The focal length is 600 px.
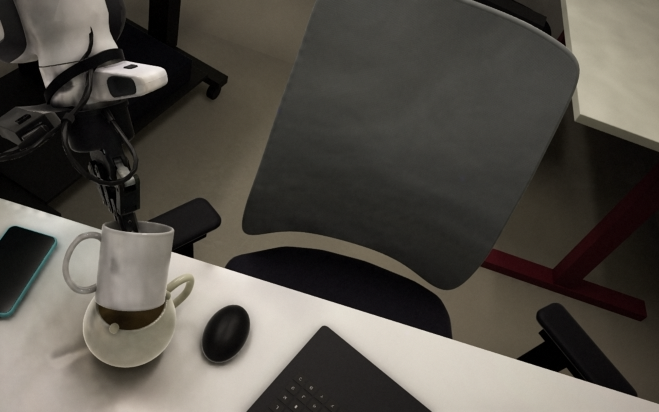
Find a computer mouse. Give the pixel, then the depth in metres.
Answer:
(234, 319), 0.852 metres

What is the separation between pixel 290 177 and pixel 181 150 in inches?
42.62

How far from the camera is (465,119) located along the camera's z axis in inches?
39.55

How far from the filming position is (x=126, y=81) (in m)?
0.649

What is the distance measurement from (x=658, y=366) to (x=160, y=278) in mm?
1896

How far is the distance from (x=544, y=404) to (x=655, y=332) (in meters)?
1.431

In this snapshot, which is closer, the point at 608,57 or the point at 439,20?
the point at 439,20

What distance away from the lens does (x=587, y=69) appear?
5.364ft

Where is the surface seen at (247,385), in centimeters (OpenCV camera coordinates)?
(-11.3, 24.9, 82.8)

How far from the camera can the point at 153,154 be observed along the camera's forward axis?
201.3cm

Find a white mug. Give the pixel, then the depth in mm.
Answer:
(137, 275), 692 mm

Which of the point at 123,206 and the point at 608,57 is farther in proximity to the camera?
the point at 608,57

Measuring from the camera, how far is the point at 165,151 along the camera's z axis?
203.5cm

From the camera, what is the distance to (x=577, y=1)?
6.220ft

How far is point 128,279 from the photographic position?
2.263 ft

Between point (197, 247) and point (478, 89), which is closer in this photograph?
point (478, 89)

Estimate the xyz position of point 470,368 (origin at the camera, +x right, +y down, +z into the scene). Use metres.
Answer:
(0.221, 0.256, 0.940)

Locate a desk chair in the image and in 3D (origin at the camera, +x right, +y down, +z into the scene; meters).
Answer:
[429,111], at (0.168, -0.159, 1.007)

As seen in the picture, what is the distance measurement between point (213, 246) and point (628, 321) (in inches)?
57.42

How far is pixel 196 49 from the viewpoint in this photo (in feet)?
7.925
